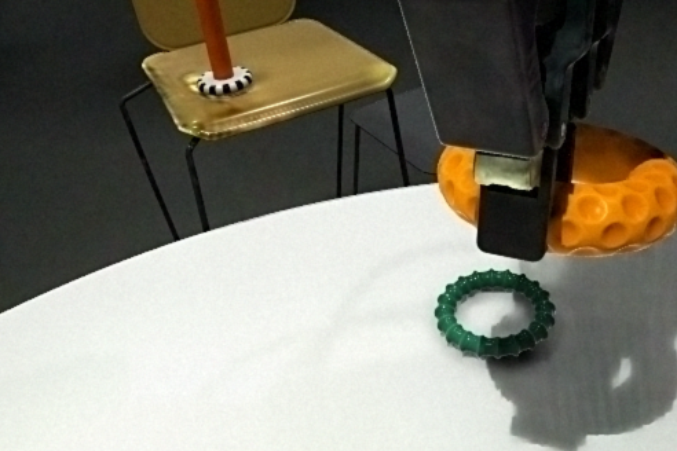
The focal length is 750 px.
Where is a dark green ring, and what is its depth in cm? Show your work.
Pixel: (535, 297)
Edges: (434, 308), (554, 318)
Apparent size = √((554 − 434)² + (318 − 308)²) = 120 px
Actual size ≈ 6.3 cm
Depth = focal length × actual size ÷ apparent size = 750 × 6.3 ÷ 120 = 39.4 cm
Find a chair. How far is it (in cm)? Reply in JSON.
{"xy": [313, 74], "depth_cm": 147.8}
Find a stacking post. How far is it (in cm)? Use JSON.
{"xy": [216, 46], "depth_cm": 139.1}
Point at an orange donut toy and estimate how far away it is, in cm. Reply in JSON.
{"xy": [590, 219], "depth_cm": 22.8}
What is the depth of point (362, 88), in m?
1.45
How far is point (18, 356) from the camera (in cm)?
40.9
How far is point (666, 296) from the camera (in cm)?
40.8
